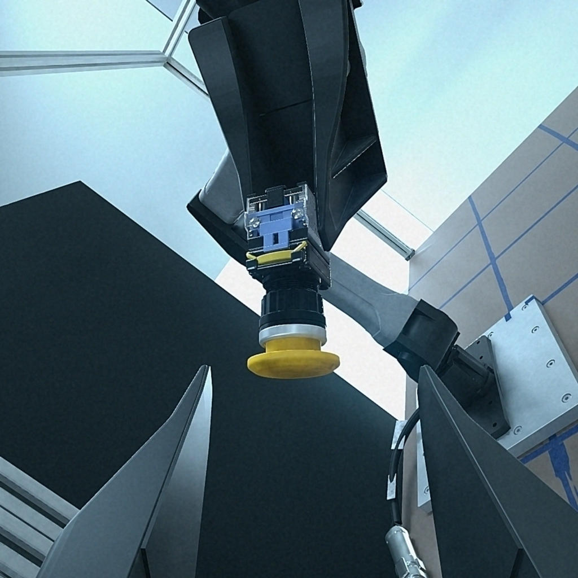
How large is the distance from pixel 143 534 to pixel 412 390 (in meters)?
0.802

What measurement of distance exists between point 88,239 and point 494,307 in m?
1.128

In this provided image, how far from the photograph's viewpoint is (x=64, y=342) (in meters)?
1.081

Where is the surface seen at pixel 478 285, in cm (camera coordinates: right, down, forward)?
(36.3, -0.6, 90.2)

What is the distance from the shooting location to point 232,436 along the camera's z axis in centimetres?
118.3

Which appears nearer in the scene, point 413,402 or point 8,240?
point 413,402

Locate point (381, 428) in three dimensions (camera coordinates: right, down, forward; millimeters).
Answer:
(316, 476, 1616)

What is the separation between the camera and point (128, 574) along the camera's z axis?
9.5cm

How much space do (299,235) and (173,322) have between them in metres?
1.217

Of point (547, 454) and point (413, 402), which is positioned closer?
point (547, 454)

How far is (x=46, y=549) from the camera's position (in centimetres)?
35.5

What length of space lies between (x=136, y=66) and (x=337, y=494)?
48.68 inches

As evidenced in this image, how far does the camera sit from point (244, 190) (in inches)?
8.71

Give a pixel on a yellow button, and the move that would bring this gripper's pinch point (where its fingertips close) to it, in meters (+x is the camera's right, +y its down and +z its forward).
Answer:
[288, 321], offset (-0.009, -0.019, 0.021)

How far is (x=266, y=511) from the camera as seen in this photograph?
1.083 metres

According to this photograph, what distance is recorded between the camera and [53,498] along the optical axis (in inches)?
15.04

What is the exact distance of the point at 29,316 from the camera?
1.074 meters

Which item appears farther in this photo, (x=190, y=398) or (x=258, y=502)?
(x=258, y=502)
